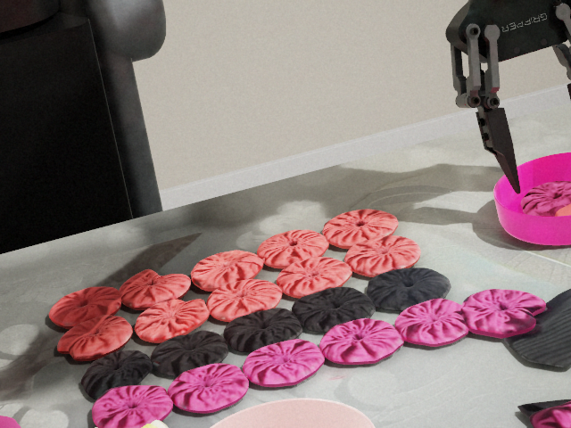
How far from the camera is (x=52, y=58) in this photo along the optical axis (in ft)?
4.454

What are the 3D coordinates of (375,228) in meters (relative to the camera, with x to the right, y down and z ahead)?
(0.061, 0.010, 1.211)

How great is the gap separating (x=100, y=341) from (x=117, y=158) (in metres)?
0.318

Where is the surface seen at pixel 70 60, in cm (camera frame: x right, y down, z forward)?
(-16.4, -11.7, 136.3)

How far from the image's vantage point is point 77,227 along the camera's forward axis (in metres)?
1.448

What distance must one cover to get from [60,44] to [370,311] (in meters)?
0.377

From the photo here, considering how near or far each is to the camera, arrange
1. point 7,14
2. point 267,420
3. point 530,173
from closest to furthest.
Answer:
point 267,420, point 530,173, point 7,14

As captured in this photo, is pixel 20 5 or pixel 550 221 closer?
pixel 550 221

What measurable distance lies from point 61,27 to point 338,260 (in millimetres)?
317

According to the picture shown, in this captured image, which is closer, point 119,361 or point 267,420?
point 267,420

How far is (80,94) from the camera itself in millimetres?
1381

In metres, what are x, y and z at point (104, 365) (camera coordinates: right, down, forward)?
(-0.112, 0.094, 1.108)

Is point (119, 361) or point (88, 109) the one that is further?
point (88, 109)

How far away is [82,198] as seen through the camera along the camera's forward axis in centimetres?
143.4

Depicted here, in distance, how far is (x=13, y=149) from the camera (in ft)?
4.567

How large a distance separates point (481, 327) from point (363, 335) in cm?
7.2

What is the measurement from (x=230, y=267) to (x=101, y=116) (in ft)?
0.835

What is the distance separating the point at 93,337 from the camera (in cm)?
114.2

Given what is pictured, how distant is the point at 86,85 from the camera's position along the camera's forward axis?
1378 millimetres

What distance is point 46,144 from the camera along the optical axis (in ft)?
4.584

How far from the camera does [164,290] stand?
1.183m

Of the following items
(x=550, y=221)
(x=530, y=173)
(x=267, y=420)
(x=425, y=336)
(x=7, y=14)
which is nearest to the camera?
(x=267, y=420)

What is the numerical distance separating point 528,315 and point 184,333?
0.722ft
